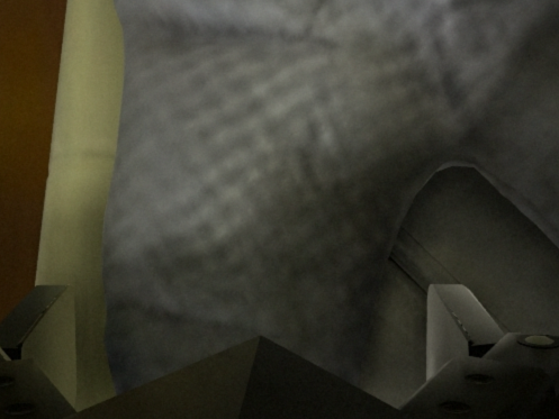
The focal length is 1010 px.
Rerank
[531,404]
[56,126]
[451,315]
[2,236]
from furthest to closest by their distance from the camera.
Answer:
[2,236] → [56,126] → [451,315] → [531,404]

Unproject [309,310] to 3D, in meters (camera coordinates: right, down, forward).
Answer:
(0.005, 0.016, 0.155)

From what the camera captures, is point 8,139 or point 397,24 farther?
point 8,139

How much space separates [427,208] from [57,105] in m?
0.08

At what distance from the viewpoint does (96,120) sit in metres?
0.20

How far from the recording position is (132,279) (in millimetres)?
161

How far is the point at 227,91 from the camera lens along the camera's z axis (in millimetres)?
161

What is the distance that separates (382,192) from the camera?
15.9 cm

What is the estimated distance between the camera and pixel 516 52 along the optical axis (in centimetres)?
15.5

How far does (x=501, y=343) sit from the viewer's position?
13.1 cm

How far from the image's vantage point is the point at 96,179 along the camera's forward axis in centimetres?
19.9

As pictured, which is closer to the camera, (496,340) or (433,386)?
(433,386)

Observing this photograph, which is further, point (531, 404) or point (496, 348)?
point (496, 348)

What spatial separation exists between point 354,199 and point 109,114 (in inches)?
2.62

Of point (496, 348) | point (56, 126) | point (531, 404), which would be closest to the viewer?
point (531, 404)

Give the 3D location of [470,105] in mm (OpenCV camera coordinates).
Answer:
(30, -17, 159)

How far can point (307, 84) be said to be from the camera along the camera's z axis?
0.519 feet

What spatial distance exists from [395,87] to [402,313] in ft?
0.17

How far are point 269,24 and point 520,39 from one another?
0.131 feet

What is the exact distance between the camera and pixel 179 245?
158 millimetres

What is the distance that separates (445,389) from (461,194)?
98mm

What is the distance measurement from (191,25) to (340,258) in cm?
4.8

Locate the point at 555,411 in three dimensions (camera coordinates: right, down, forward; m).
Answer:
(0.031, 0.022, 0.112)
